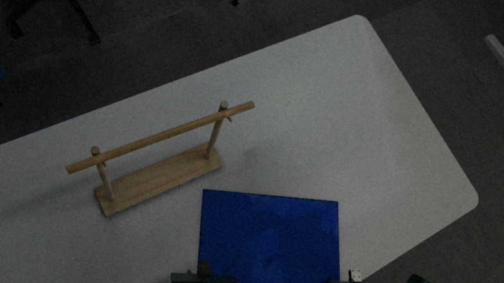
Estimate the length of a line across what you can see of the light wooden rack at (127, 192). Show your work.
True span: about 33.0 cm
Edge pixels: (95, 193), (214, 145)
Span in pixels = sqrt((214 - 95)^2 + (193 - 145)^2) = 128 px
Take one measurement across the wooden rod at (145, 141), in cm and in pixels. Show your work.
True span: about 37.0 cm
Edge pixels: (66, 170), (254, 103)
Span in pixels = sqrt((254 - 66)^2 + (170 - 103)^2) = 200 px
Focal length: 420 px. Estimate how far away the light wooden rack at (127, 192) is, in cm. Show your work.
Distance from the camera = focal length * true span / span in pixels = 420 * 33.0 / 128 = 108.3 cm
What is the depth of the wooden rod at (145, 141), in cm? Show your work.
Distance from the camera = focal length * true span / span in pixels = 420 * 37.0 / 200 = 77.7 cm
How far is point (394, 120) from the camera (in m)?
1.376
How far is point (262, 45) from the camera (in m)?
2.218
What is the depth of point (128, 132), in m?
1.159
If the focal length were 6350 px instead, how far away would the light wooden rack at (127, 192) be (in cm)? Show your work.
Distance from the camera = focal length * true span / span in pixels = 6350 * 33.0 / 128 = 1637.1 cm
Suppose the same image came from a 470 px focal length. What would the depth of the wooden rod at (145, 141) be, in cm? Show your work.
Distance from the camera = focal length * true span / span in pixels = 470 * 37.0 / 200 = 87.0 cm
